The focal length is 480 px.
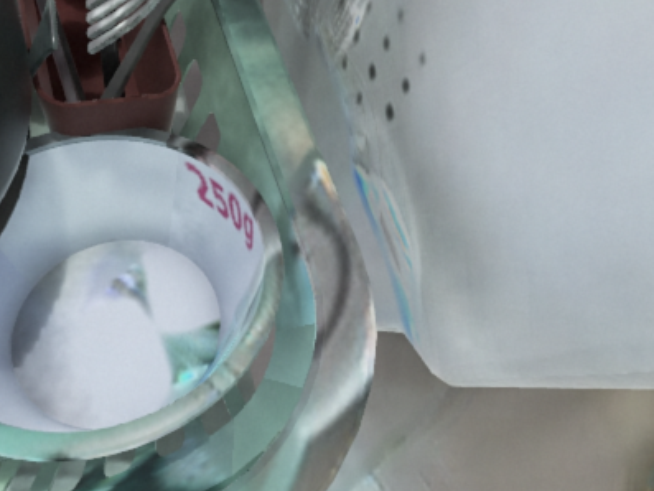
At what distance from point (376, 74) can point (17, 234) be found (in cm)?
15.3

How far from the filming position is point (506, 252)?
13.0cm

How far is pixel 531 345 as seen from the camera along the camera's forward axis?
0.131 metres

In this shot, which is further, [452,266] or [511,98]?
[452,266]

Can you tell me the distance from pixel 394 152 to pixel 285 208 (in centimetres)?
4.4

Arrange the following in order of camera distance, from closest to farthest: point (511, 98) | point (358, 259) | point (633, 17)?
point (633, 17) → point (511, 98) → point (358, 259)

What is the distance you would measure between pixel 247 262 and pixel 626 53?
0.136 meters

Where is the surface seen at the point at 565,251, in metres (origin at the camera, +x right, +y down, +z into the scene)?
(0.053, 0.001, 0.112)

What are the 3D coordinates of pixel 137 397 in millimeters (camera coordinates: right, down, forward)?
(-74, 58, 187)

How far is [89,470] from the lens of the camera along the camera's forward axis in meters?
0.166

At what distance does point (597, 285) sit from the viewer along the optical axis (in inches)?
4.19

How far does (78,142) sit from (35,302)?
7.1cm

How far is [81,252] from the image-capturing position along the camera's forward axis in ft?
0.695

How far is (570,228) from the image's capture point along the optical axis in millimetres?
109

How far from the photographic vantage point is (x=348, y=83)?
0.639 feet

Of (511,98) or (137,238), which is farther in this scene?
(137,238)

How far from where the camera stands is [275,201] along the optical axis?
0.580ft
